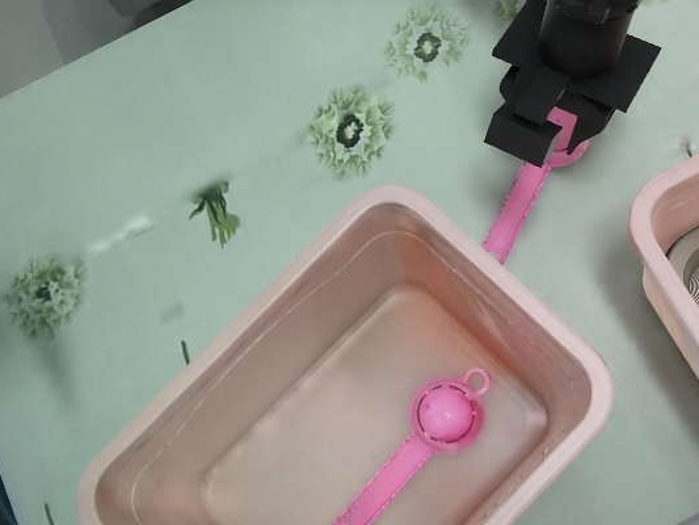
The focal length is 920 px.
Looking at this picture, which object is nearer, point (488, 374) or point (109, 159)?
point (488, 374)

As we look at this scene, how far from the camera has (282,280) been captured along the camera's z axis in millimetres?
632

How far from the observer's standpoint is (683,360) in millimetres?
742

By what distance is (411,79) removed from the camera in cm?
84.1

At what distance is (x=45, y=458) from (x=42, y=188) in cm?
25.0

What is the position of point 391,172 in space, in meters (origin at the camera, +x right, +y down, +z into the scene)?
(0.038, -0.080, 0.822)

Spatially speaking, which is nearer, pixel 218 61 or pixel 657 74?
pixel 657 74

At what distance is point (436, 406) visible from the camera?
0.735 meters

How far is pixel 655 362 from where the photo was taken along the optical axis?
29.33 inches

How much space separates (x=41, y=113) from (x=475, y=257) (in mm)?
492

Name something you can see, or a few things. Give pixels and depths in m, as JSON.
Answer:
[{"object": "pink egg separator", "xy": [457, 424], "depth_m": 0.730}]

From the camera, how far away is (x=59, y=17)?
136.4 cm

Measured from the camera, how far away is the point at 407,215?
2.122ft

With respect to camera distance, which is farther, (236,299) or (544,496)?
(236,299)

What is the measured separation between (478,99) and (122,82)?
0.339 meters

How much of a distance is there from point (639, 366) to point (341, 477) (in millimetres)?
260

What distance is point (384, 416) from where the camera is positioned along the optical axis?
0.765m

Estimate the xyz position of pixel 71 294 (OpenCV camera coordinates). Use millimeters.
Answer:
(-252, 29, 841)
